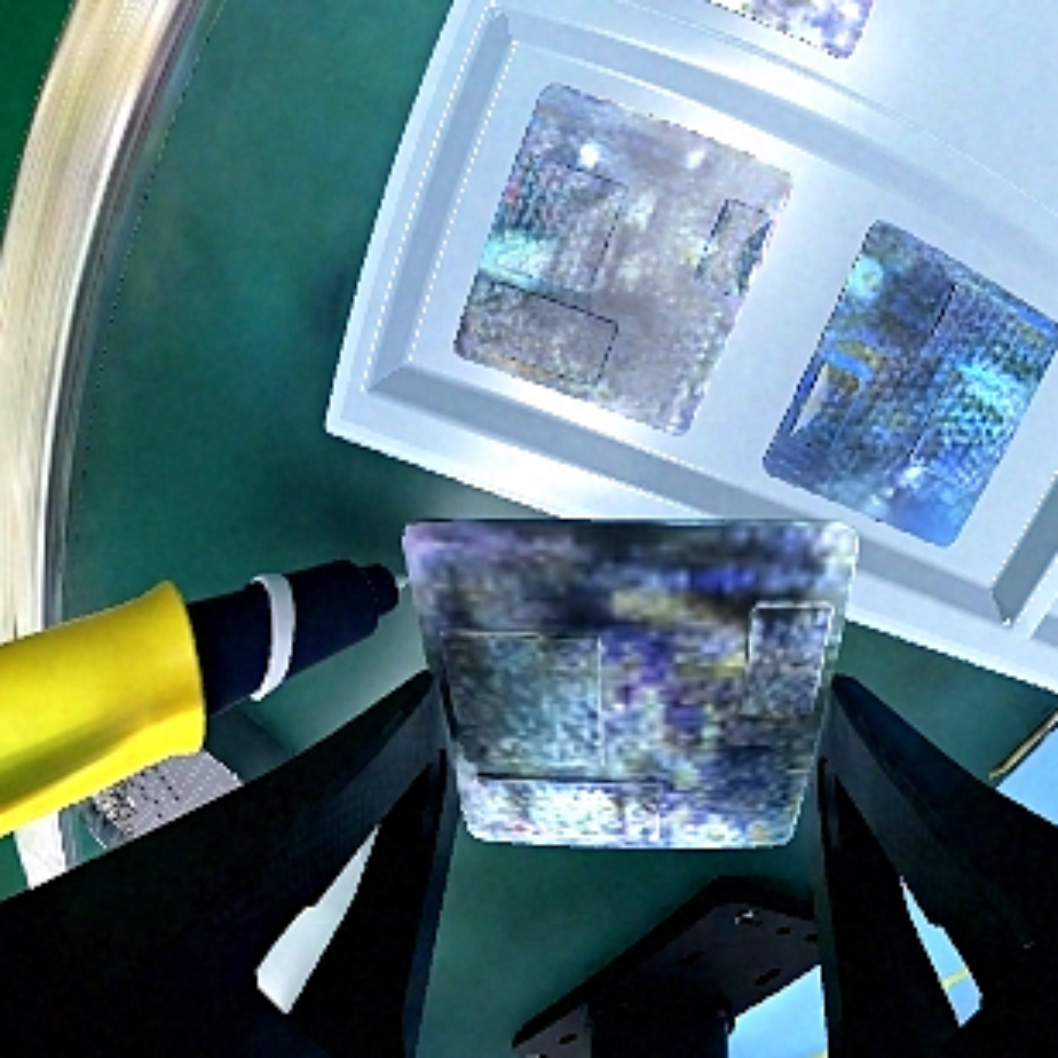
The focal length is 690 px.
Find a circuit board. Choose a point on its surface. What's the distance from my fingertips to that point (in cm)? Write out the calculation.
Where the fingertips would meet: pixel (629, 713), depth ≈ 9.9 cm
Circuit board: pixel (606, 630), depth ≈ 9.1 cm
Ahead = object depth − fingertip depth = 9.1 − 9.9 = -0.8 cm
Right of the fingertips ≈ -0.3 cm
Down from the fingertips ≈ -1.4 cm
Distance = √(ahead² + right² + down²) = √((-0.8)² + (-0.3)² + (-1.4)²) = 1.6 cm
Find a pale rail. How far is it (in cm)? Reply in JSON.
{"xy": [53, 187], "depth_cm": 13.7}
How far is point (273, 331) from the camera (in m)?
0.160
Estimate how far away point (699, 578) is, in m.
0.086
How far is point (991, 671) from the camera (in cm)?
19.3
